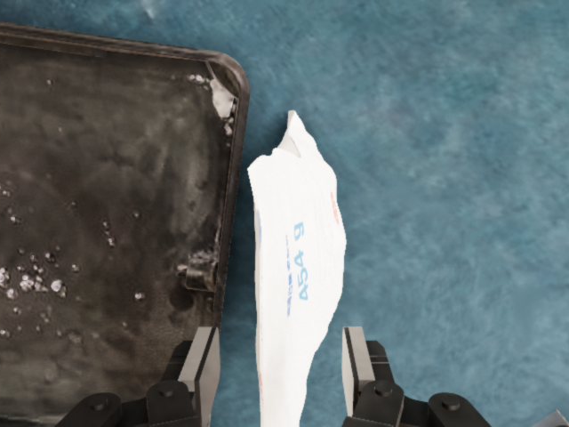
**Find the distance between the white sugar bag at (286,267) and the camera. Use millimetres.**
232

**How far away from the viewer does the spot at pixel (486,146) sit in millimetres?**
345

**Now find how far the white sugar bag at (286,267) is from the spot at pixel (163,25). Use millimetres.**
175

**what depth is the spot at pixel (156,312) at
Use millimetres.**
375

